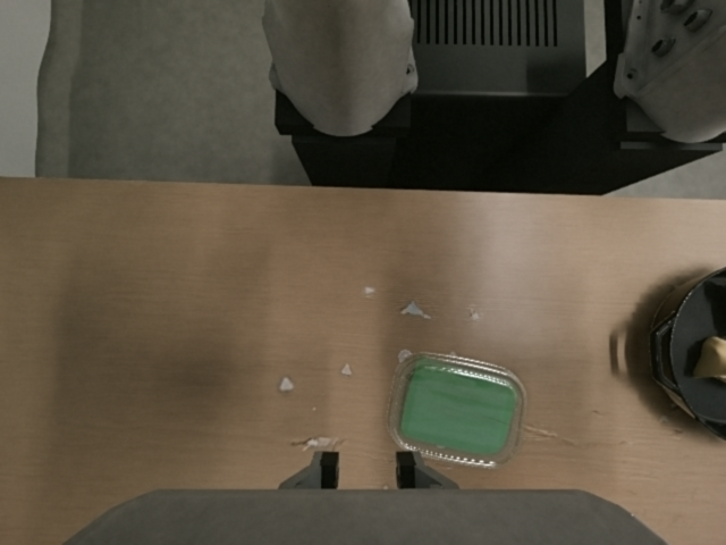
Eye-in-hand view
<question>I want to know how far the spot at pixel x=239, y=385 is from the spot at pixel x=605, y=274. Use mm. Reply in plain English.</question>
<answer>Just about 492 mm.</answer>
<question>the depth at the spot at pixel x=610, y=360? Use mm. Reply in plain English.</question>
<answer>It's about 322 mm away.</answer>
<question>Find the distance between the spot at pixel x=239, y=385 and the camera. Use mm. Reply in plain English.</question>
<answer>Somewhere near 316 mm.</answer>
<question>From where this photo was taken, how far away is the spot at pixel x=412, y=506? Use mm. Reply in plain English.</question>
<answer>I'd estimate 96 mm.</answer>
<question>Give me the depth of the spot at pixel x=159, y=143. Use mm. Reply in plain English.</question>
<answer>I'd say 1088 mm.</answer>
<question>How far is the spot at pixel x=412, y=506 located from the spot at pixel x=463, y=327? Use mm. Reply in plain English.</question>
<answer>About 252 mm apart.</answer>
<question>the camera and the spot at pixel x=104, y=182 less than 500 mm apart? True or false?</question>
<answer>True.</answer>
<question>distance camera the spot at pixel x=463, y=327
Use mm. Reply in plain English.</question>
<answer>Roughly 322 mm from the viewpoint.</answer>
